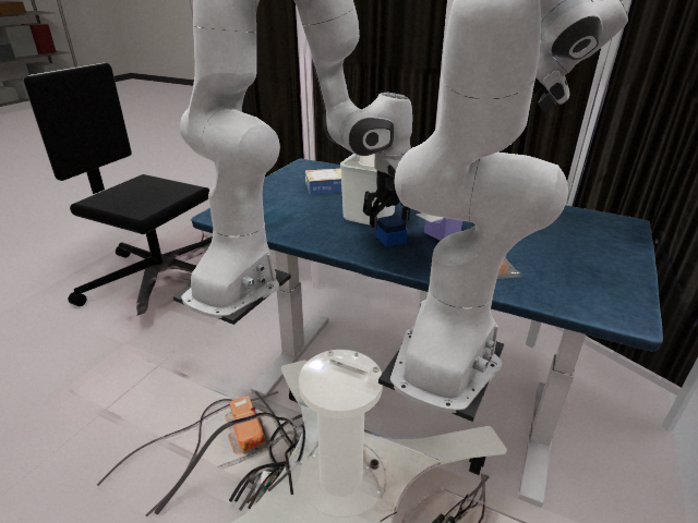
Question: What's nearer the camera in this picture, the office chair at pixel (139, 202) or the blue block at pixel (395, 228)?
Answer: the blue block

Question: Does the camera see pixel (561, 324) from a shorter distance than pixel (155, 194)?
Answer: yep

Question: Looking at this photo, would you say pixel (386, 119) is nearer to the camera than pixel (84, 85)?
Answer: yep

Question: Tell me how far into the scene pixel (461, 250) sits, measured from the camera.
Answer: approx. 75 centimeters

